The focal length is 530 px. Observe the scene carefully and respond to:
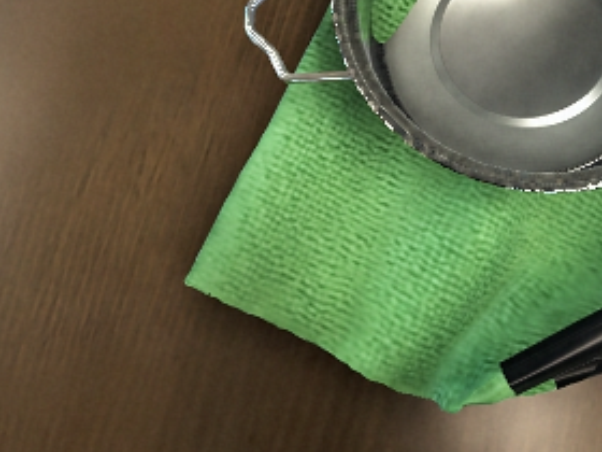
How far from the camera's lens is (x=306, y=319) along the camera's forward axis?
0.154 m

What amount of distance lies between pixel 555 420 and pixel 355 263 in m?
0.075

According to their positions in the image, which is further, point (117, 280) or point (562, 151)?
point (117, 280)

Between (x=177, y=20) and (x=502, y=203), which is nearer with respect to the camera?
(x=502, y=203)

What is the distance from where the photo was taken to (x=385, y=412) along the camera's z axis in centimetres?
15.9

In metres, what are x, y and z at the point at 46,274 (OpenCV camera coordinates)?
(-0.073, 0.013, 0.176)

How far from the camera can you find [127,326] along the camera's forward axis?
0.172 meters

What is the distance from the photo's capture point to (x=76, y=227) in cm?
17.5

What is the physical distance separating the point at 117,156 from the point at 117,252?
0.029 m

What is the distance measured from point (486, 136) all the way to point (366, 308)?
0.058 meters

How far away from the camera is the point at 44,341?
176mm

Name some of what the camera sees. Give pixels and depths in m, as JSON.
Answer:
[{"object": "silver metal pot", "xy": [553, 46], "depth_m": 0.135}]

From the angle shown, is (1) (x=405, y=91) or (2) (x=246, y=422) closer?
(1) (x=405, y=91)

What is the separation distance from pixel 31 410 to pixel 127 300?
0.041 meters

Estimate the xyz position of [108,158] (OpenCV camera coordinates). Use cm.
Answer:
(-5.6, -2.2, 17.4)

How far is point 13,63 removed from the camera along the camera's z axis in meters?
0.179

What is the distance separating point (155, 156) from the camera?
0.172 meters

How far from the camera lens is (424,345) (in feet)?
0.462
